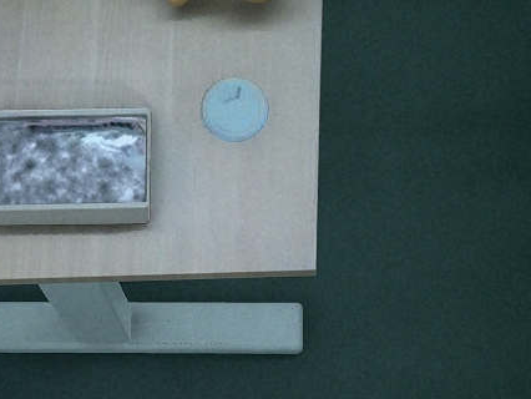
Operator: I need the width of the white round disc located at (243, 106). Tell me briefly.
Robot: 0.07 m, roughly.
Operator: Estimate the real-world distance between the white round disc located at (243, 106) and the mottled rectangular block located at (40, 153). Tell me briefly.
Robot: Looks like 0.23 m.
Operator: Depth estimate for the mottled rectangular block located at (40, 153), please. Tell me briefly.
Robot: I'd say 1.99 m.
